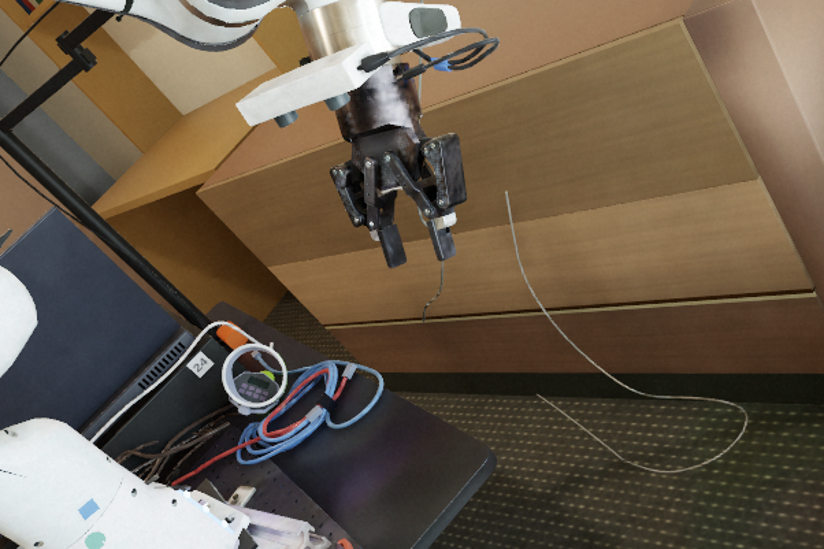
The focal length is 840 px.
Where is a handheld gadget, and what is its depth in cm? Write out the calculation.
Location: (252, 392)
Edge pixels: (254, 343), (254, 413)
Size in pixels = 413 - 343 = 70 px
Physical size ~ 10.1 cm
Depth = focal length * physical size / size in pixels = 840 * 10.1 / 70 = 121.2 cm
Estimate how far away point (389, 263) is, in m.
0.779
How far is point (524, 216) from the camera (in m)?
1.531
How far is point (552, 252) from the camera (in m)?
1.574
